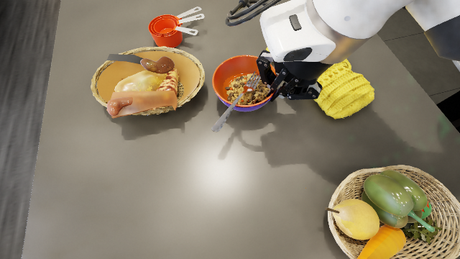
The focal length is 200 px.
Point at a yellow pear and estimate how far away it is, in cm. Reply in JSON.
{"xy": [357, 219], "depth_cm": 31.8}
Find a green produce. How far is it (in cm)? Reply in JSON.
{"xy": [397, 188], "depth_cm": 32.5}
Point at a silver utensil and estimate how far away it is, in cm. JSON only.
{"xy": [218, 125], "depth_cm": 37.2}
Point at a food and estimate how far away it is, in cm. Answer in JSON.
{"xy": [126, 102], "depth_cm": 40.8}
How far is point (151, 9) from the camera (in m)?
0.667
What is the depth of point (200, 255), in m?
0.368
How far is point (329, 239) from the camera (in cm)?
37.7
